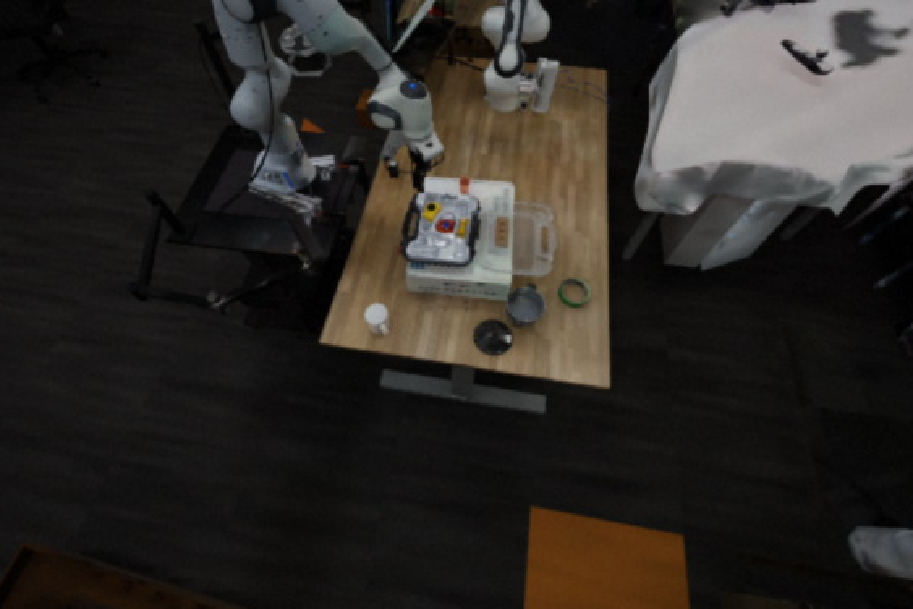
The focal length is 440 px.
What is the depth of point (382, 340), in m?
1.42
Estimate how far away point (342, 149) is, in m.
1.76
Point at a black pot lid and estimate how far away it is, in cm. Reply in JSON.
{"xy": [494, 331], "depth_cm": 139.8}
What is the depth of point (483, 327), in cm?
142.2
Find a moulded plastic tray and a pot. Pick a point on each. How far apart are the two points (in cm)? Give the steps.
Moulded plastic tray: pixel (445, 247), depth ~ 141.7 cm
Pot: pixel (523, 310), depth ~ 146.0 cm
Offset in the image plane ~ 32.8 cm
Depth offset = 146.0 - 141.7 = 4.3 cm
Total distance = sqrt(offset in the image plane**2 + depth offset**2) = sqrt(32.8**2 + 4.3**2) = 33.1 cm
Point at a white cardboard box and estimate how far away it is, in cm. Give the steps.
Position in the image: (468, 285)
Edges: (406, 271), (511, 280)
Apparent span = sqrt((511 - 406)**2 + (280 - 271)**2) = 105 px
True span ~ 33.3 cm
Distance = focal length * true span / apparent span = 440 * 33.3 / 105 = 139.5 cm
